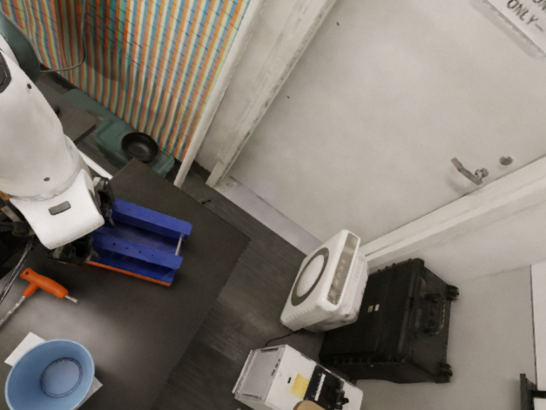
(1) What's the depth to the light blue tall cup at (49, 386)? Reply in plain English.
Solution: The distance between the camera and the light blue tall cup at (49, 386) comes out to 0.49 m.
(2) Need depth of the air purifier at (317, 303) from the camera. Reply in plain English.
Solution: The camera is separated from the air purifier at (317, 303) by 1.36 m.
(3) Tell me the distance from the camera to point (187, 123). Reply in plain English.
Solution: From the lens, point (187, 123) is about 1.45 m away.
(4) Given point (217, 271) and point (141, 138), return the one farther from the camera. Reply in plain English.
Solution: Of point (217, 271) and point (141, 138), the one with the larger depth is point (141, 138).
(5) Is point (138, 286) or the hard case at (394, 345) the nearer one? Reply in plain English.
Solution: Looking at point (138, 286) and the hard case at (394, 345), the camera sits closer to point (138, 286).
